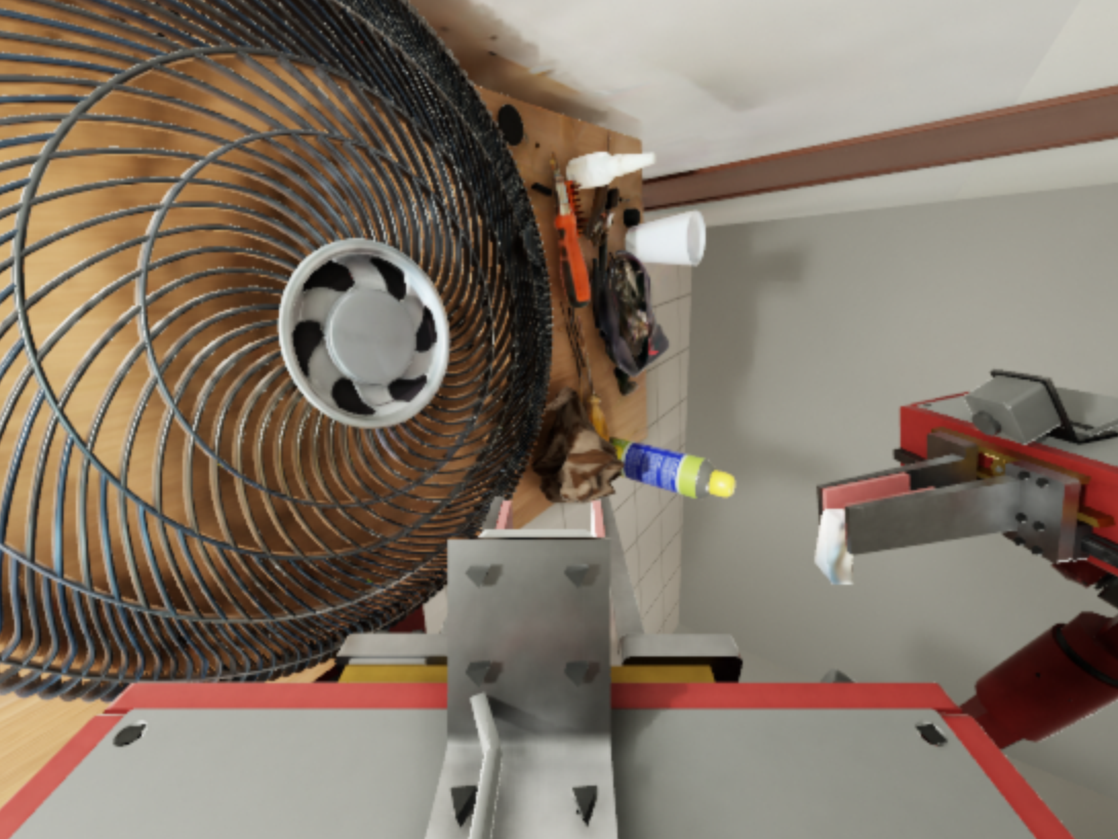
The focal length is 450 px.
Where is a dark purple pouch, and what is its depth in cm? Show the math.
Position in the image: (606, 316)
Opposite edges: (603, 234), (642, 371)
Span in the image = √((642 - 603)² + (371 - 234)²) = 142 px
Real span ≈ 24.0 cm
Depth = focal length · real span / span in the image = 450 · 24.0 / 142 = 76.1 cm
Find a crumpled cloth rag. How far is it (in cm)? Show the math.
Position in the image: (577, 454)
Opposite edges: (538, 475), (598, 434)
Span in the image = √((598 - 538)² + (475 - 434)²) = 73 px
Real span ≈ 10.1 cm
Depth = focal length · real span / span in the image = 450 · 10.1 / 73 = 62.3 cm
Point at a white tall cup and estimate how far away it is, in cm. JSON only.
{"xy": [669, 245], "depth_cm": 70.7}
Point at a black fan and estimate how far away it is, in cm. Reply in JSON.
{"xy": [376, 364], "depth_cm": 30.9}
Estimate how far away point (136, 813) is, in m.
0.068
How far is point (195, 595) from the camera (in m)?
0.342
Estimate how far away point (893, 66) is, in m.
0.625
